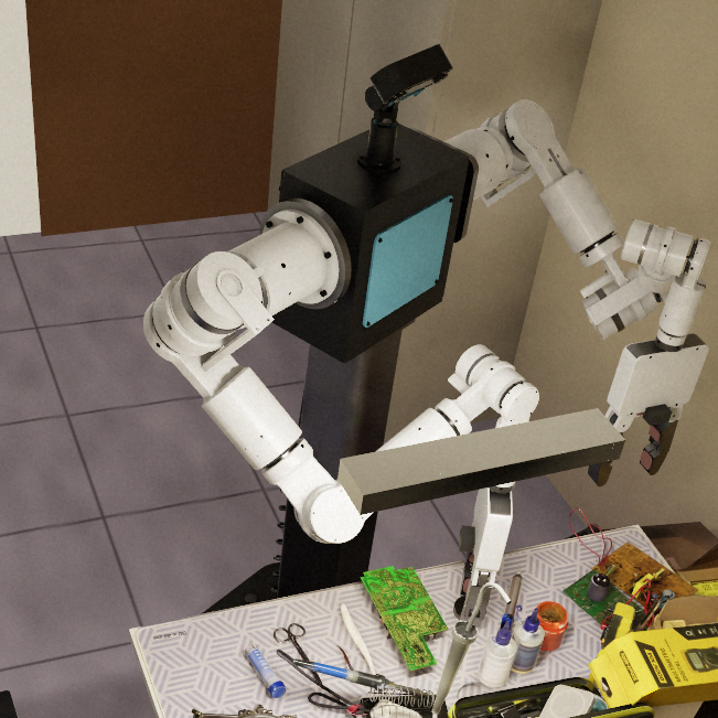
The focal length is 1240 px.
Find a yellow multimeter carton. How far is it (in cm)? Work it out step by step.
Pixel: (681, 670)
Opposite edges: (664, 628), (673, 704)
Size in the image = √((673 - 664)² + (704 - 628)²) = 77 px
Physical size ≈ 12.0 cm
Depth = focal length · physical size / size in the image = 1240 · 12.0 / 77 = 193.2 cm
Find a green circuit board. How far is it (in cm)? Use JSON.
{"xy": [407, 607], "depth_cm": 212.0}
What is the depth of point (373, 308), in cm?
203.0
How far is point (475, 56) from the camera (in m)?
3.014
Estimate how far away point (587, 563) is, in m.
2.318
